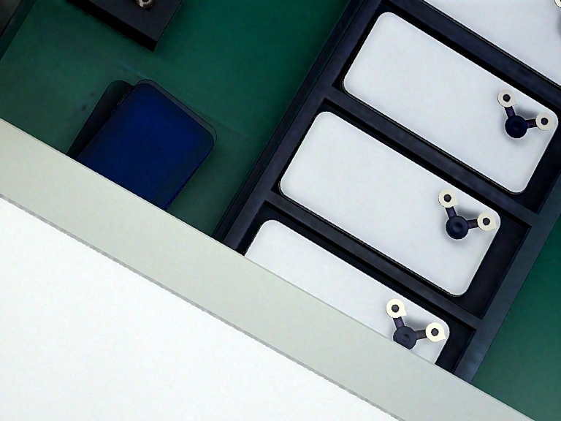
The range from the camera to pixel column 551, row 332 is 119 centimeters.
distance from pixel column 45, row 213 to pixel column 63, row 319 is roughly 5 centimeters
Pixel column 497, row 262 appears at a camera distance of 114 centimeters.
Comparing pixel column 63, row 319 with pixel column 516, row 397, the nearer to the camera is pixel column 63, row 319.
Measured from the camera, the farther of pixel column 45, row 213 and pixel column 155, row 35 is pixel column 155, row 35.
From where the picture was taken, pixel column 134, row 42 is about 116 centimeters away.
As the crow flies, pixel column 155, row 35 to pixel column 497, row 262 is 30 centimeters.
